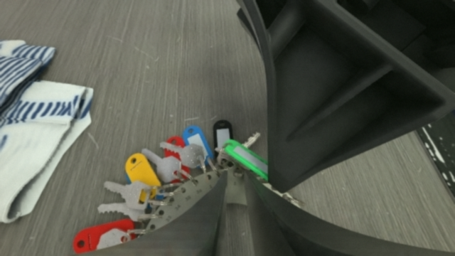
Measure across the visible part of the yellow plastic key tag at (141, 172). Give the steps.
Real span ~ 2.3 cm
Edge pixels: (130, 179), (151, 167)
Span in the image = sqrt((151 - 130)**2 + (179 - 167)**2) = 24 px
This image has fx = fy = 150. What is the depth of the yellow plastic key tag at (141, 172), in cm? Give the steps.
Depth = focal length * real span / span in the image = 150 * 2.3 / 24 = 14.4 cm
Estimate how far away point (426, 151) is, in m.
0.172
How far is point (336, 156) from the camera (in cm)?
7.3
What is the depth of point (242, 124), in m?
0.179
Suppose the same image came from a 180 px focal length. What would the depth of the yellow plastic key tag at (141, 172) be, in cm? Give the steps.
Depth = focal length * real span / span in the image = 180 * 2.3 / 24 = 17.2 cm
